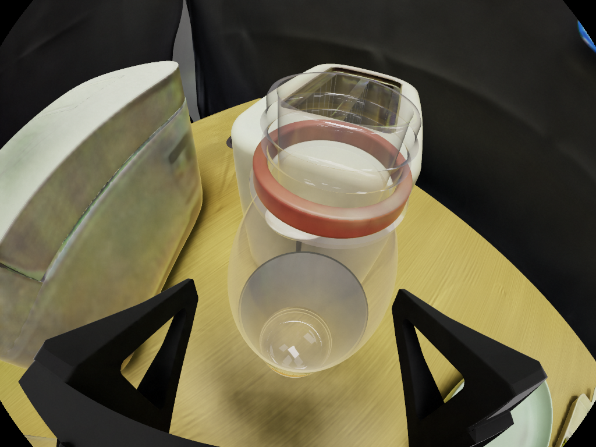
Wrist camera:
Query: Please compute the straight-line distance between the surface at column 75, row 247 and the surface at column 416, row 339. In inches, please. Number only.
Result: 7.4
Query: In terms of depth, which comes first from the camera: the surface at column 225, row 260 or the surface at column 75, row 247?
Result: surface at column 75, row 247
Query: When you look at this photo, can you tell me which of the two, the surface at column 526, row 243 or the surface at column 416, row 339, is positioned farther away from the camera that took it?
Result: surface at column 526, row 243
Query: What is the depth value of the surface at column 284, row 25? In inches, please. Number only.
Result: 14.5
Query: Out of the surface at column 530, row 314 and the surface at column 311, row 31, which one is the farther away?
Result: surface at column 311, row 31
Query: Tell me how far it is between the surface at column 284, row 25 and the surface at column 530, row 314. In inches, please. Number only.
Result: 26.3
